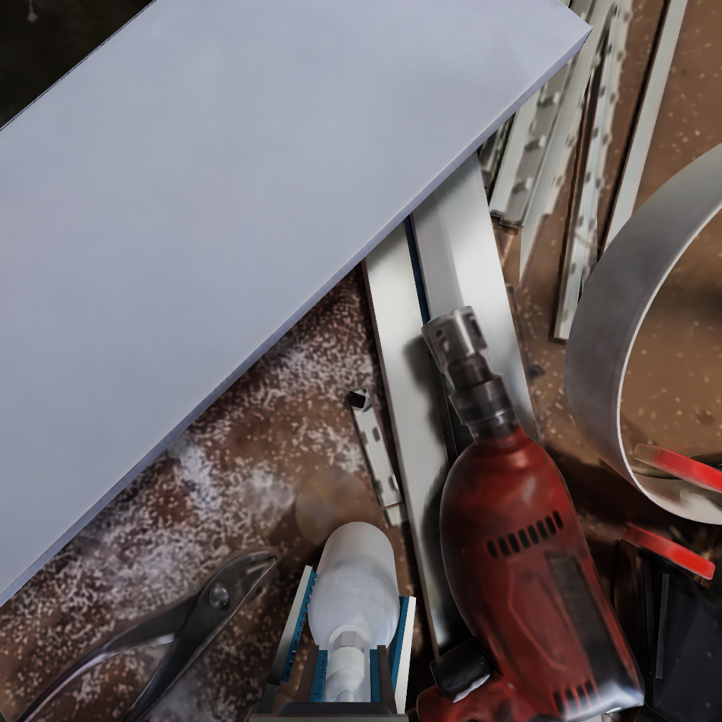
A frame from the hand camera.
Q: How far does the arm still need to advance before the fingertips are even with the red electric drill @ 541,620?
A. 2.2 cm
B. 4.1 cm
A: B
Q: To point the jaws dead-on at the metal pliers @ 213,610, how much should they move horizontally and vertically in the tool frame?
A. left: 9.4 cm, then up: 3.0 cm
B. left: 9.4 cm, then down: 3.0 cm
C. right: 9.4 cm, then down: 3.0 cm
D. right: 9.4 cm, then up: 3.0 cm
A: B
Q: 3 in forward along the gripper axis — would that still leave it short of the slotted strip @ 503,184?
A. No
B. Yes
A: B
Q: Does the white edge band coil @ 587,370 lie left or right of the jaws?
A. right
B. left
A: A
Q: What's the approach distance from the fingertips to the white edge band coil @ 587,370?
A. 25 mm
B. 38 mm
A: B
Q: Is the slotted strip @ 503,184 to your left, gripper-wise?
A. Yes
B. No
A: B
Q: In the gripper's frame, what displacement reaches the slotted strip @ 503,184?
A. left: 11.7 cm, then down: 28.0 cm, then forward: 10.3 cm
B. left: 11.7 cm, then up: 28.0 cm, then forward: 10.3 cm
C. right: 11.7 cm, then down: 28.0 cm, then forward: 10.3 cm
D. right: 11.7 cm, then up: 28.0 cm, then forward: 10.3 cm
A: D
